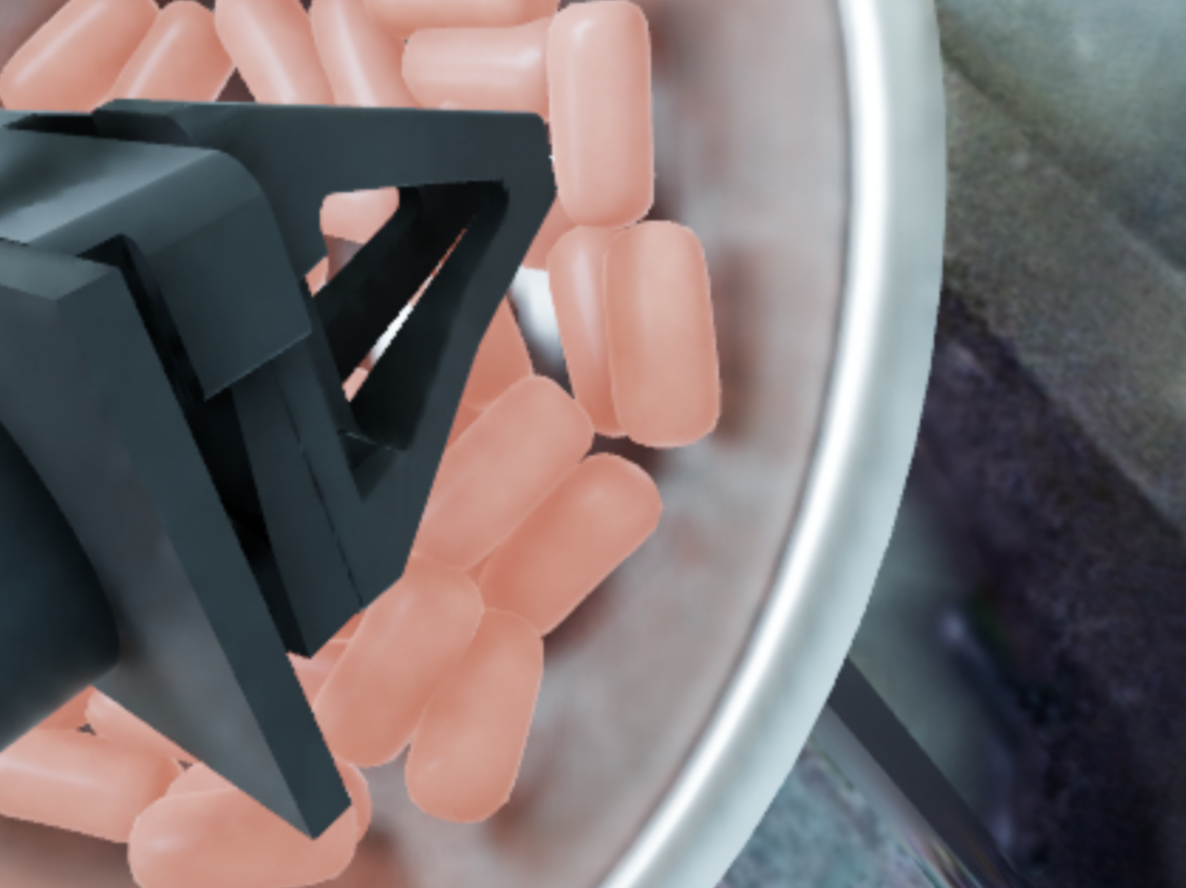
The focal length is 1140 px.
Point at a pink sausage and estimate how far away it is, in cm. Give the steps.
Pixel: (612, 123)
Edges: (596, 2), (603, 229)
Size in the image = √((603 - 596)² + (229 - 2)²) = 227 px
Real size ≈ 3.8 cm
Distance = focal length · real size / size in the image = 1140 · 3.8 / 227 = 19.1 cm
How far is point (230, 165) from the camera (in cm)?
11.0
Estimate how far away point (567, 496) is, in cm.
20.1
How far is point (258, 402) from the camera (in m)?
0.128
